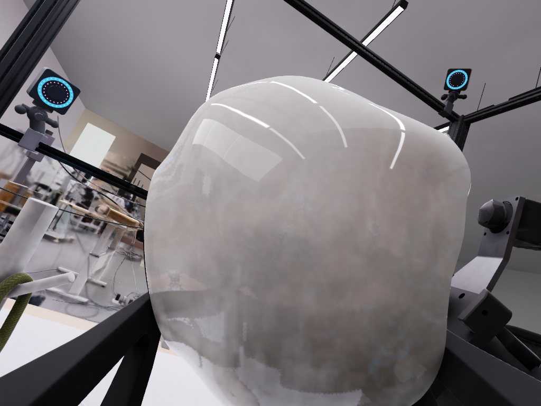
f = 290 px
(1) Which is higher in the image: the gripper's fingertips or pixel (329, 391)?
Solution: In the image, the gripper's fingertips appear higher than pixel (329, 391).
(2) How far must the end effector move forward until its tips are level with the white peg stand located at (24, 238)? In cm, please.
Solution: Close to 9.5 centimetres.
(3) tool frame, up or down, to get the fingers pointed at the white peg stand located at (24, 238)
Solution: You'd move down.
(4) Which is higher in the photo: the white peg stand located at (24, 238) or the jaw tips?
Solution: In the photo, the white peg stand located at (24, 238) appears higher than the jaw tips.
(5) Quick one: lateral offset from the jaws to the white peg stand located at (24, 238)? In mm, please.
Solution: Estimate: 175 millimetres to the left.
